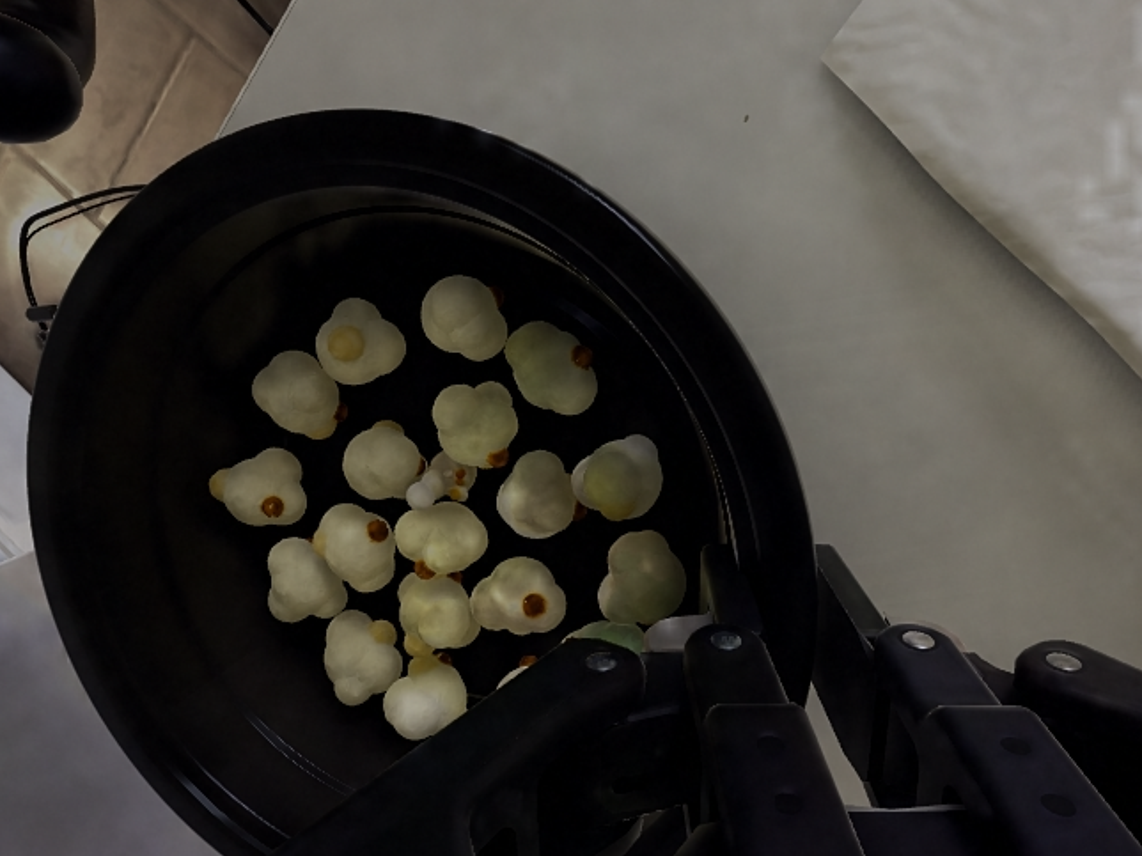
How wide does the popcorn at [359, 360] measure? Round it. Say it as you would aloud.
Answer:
two centimetres
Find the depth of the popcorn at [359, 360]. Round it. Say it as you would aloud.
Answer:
nineteen centimetres
